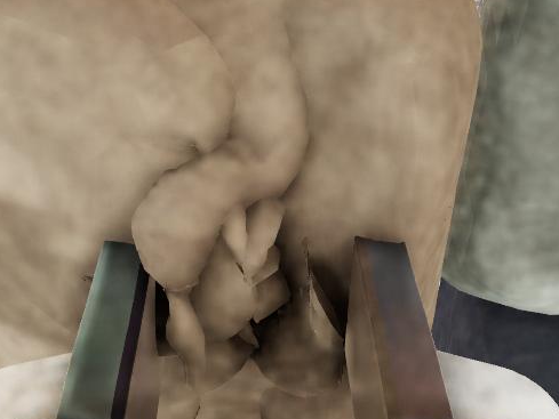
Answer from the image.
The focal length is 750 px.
From where this photo was taken, how far away is pixel [262, 246]? Answer in metres. Number only.
Answer:
0.10
How far away does pixel [512, 298] sit from the point where this was shot? Answer in metres. Number only.
Answer:
0.20
Does pixel [477, 400] lie farther from the camera than pixel [296, 387]? Answer yes or no.
Answer:
No
How much distance separates the camera from pixel [73, 3]? Answer in metres. Number only.
Answer:
0.09
Range to pixel [272, 296]? Answer in metres. Number only.
Answer:
0.11
